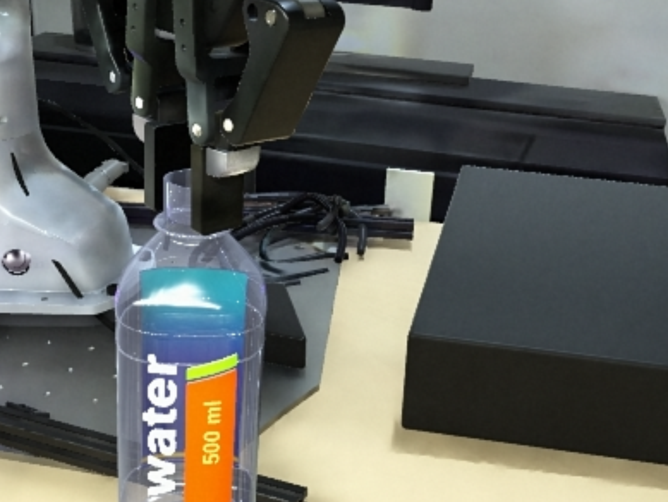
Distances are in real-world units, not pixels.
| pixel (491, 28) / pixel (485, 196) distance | 1.27 m |
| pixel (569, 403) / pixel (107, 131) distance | 1.50 m |
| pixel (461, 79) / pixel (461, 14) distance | 0.20 m |
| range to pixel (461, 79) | 2.12 m |
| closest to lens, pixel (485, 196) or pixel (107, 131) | pixel (485, 196) |
